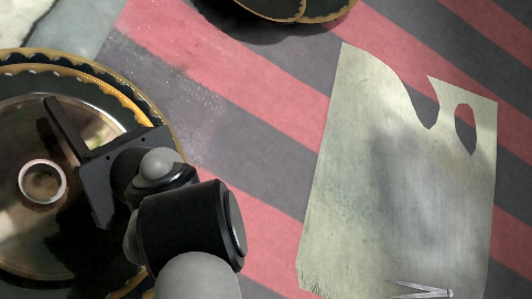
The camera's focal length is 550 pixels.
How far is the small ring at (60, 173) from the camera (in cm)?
60.6
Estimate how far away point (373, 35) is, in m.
0.955
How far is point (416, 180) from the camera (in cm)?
89.2
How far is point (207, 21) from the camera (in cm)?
81.4
